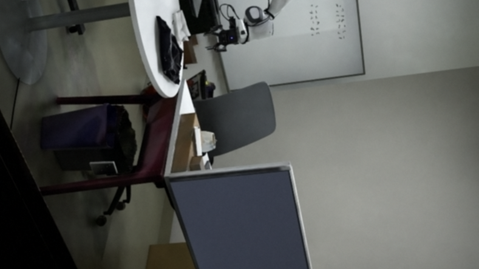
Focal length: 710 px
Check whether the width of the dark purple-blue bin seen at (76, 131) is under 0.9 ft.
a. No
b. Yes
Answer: b
